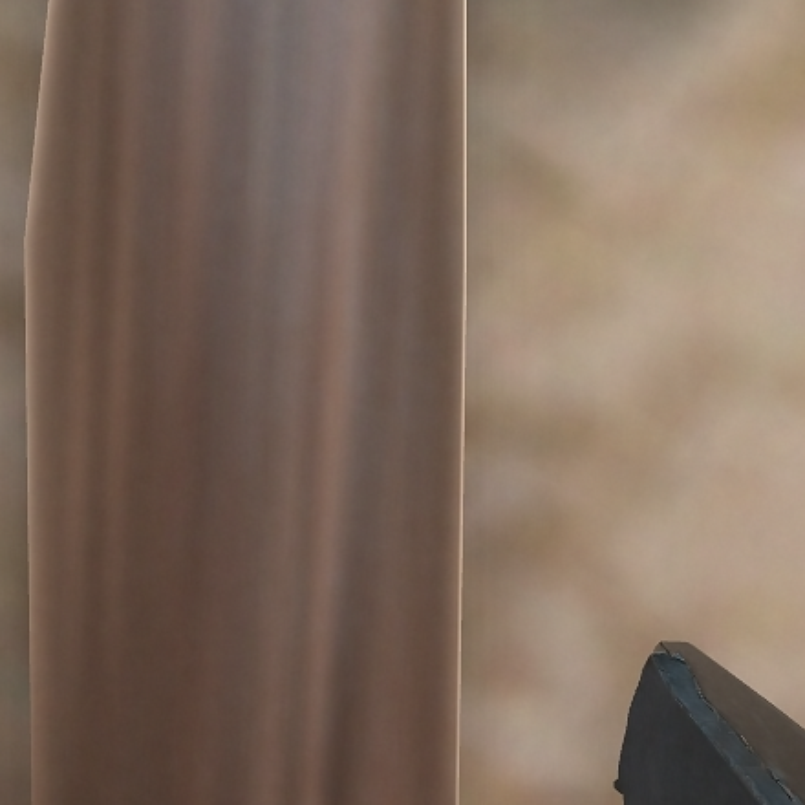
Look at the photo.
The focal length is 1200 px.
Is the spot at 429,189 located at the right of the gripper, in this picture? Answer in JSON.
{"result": true}
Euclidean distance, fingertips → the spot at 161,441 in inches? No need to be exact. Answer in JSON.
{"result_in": 1}
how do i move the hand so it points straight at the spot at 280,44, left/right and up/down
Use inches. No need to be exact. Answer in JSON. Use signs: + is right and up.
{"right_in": 0, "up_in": 2}
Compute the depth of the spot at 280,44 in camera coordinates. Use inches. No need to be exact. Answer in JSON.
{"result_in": 3}
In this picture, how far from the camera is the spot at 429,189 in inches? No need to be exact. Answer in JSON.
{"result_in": 4}
